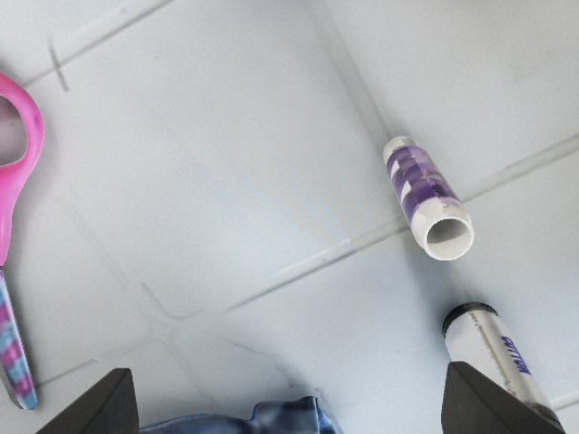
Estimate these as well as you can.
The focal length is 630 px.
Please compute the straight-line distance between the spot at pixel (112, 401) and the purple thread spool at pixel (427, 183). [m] 0.088 m
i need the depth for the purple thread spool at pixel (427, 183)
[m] 0.150 m
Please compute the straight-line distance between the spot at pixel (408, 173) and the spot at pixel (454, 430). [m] 0.071 m
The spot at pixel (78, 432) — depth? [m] 0.083 m
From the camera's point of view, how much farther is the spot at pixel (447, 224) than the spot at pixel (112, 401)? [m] 0.056 m
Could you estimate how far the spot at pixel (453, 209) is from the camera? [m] 0.139 m
